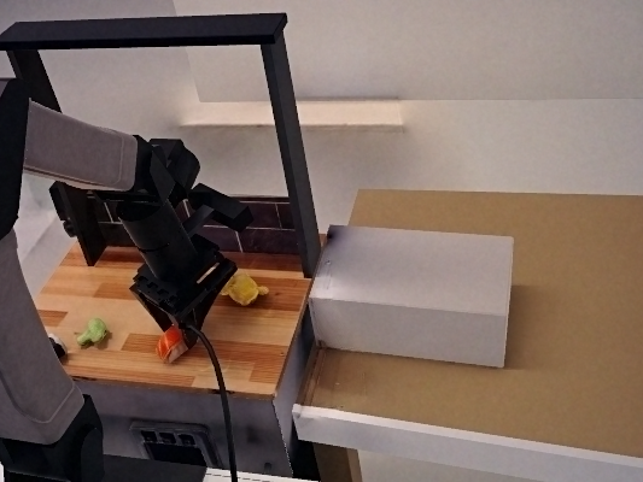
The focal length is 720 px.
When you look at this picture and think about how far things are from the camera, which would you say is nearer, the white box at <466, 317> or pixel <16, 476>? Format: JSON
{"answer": "pixel <16, 476>"}
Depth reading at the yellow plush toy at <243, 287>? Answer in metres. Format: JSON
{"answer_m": 0.939}
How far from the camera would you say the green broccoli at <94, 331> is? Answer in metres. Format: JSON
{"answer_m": 0.925}
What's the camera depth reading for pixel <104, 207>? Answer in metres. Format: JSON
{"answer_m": 1.048}
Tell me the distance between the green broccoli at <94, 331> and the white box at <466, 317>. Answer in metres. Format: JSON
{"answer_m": 0.480}
